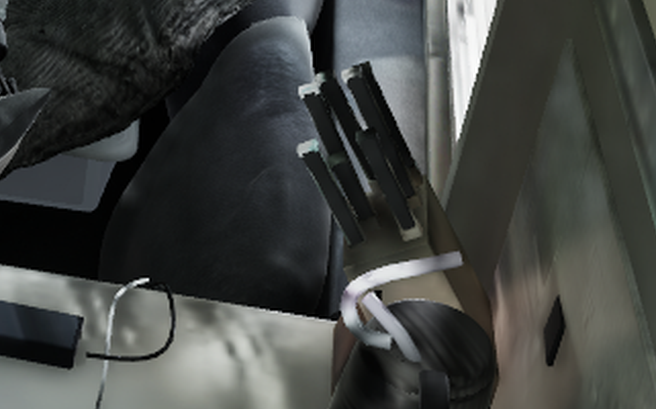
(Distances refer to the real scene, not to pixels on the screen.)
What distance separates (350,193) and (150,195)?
84.7 centimetres

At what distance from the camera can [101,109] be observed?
8.612 feet

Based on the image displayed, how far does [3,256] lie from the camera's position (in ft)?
8.864

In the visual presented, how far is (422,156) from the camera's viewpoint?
8.227 ft

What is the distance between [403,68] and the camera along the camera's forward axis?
269.1cm

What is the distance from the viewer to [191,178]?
241.8 cm

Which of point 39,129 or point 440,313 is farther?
point 39,129

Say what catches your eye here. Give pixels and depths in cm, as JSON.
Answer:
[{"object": "kitchen knives", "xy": [403, 170], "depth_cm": 174.9}]

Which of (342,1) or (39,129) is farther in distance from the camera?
(342,1)

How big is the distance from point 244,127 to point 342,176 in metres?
0.700

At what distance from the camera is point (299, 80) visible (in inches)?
98.86

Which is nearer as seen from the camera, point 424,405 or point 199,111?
point 424,405

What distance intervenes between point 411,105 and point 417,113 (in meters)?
0.021

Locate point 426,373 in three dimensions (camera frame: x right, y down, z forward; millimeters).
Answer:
(82, 141, 1586)

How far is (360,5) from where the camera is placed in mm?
2819

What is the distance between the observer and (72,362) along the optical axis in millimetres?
1787

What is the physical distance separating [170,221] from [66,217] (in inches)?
18.01

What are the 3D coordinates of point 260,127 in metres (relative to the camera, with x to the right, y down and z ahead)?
(-0.086, -0.098, 2.411)
